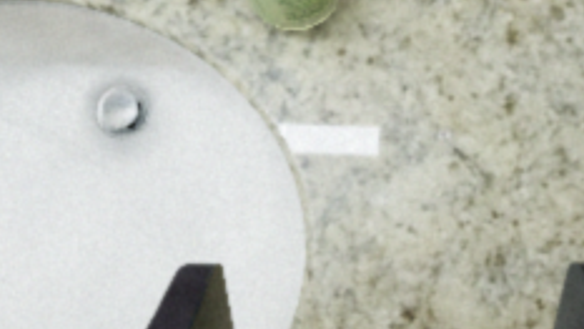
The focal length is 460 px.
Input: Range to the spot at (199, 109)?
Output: 493 mm
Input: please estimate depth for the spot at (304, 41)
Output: 329 mm
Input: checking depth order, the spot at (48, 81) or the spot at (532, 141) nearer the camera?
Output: the spot at (532, 141)
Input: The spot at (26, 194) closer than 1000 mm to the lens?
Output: yes
